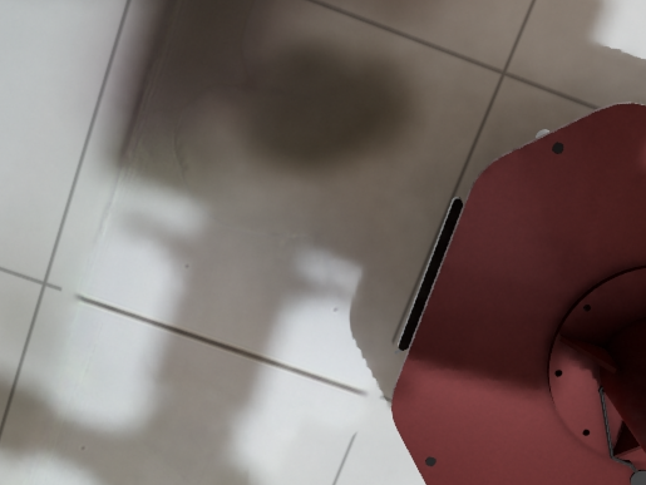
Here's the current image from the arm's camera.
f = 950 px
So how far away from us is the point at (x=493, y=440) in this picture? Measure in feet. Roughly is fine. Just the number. 4
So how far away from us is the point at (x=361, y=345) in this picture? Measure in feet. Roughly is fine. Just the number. 5
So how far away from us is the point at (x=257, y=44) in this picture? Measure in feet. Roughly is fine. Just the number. 4
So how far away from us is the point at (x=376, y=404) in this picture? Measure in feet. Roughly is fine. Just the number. 5
